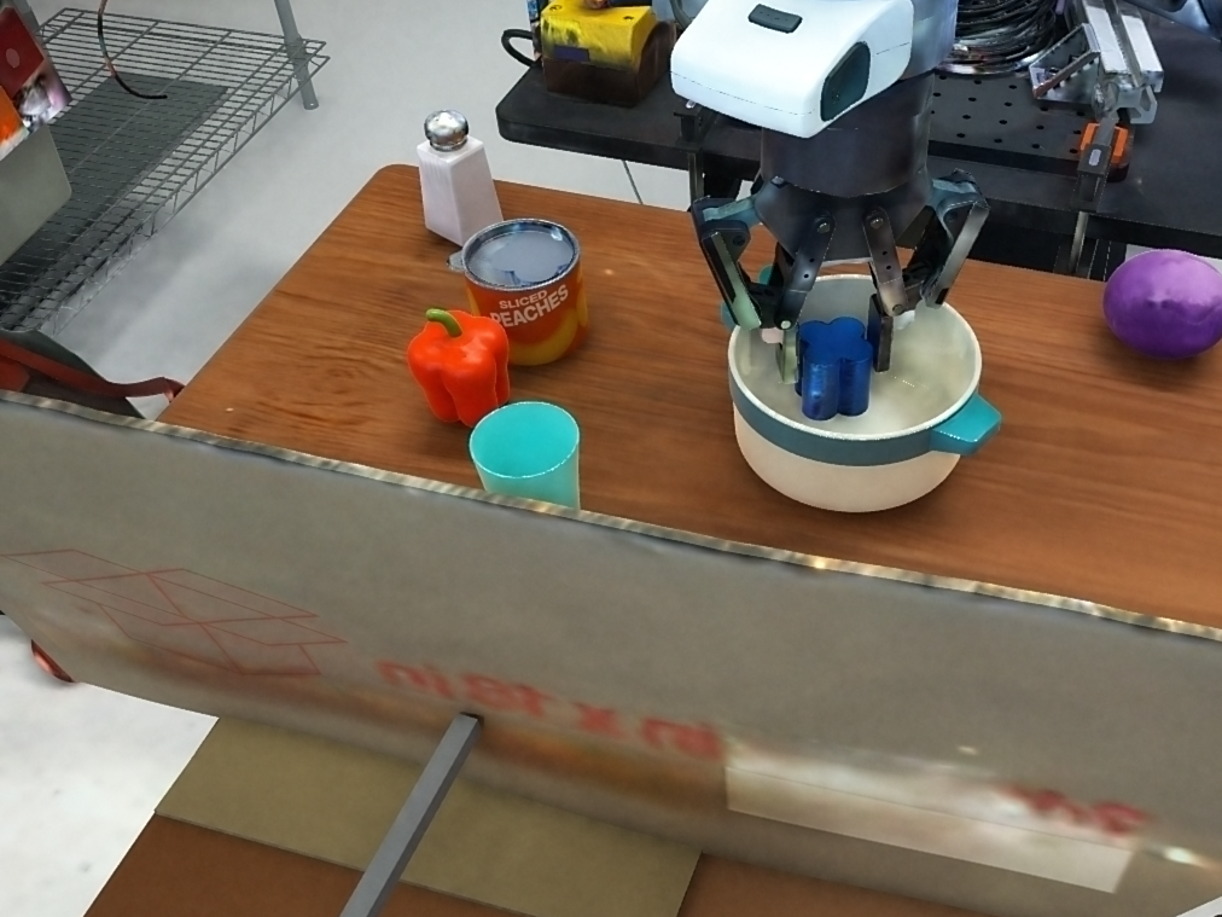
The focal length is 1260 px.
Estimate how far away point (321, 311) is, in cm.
73.6
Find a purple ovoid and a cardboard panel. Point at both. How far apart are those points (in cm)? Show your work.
Purple ovoid: pixel (1191, 302), depth ≈ 66.9 cm
Cardboard panel: pixel (167, 541), depth ≈ 50.4 cm
Offset in the image plane ≈ 47.8 cm
Depth offset = 66.9 - 50.4 = 16.5 cm
Straight-line distance = sqrt(offset in the image plane^2 + depth offset^2) = sqrt(47.8^2 + 16.5^2) = 50.6 cm
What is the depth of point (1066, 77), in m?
0.874
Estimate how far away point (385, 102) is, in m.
2.335
